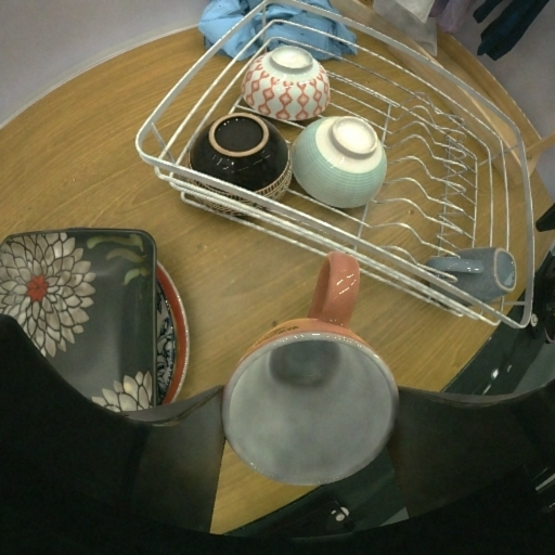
I need to line up with the white wire dish rack at (530, 243). How far sideways?

0.278m to the right

Robot, is the light green bowl at (350, 145) under 0.099m from your finger tips? Return a boolean.

False

How far up or down in the gripper frame must the TCP shift to be aligned with the white wire dish rack at (530, 243)?

0.024m up

Would the gripper still be short of the white wire dish rack at (530, 243) after advancing 0.09m in the direction it points? Return a boolean.

True

